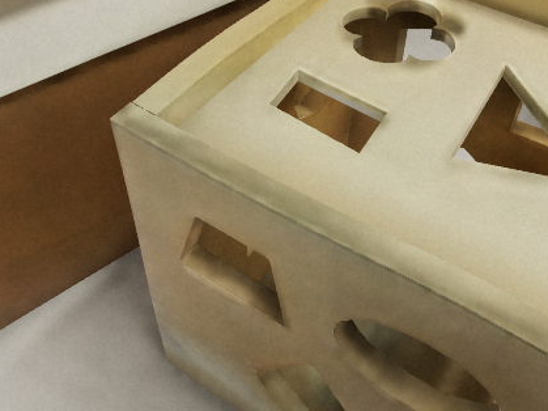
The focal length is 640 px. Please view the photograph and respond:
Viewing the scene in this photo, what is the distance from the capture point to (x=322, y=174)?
6.92 inches

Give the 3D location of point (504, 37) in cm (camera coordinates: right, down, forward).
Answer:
(7.9, -5.8, 21.9)

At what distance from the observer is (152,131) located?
0.173 meters

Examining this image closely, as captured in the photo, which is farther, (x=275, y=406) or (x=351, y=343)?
(x=275, y=406)

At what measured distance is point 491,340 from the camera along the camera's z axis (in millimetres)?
141

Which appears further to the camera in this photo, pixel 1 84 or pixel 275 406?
pixel 275 406

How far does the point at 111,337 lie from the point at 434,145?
177 mm

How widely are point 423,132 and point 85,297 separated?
187 millimetres

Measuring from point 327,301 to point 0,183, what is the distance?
0.451ft

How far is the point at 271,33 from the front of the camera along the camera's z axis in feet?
0.690

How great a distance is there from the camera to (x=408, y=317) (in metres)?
0.153

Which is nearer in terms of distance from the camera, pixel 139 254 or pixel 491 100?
pixel 491 100

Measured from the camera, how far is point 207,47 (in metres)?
0.197

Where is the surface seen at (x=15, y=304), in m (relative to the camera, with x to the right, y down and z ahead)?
(-0.115, 0.044, 0.286)

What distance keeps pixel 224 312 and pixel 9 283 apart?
0.377 ft

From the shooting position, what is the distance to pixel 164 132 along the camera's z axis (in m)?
0.173

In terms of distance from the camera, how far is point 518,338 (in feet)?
0.442
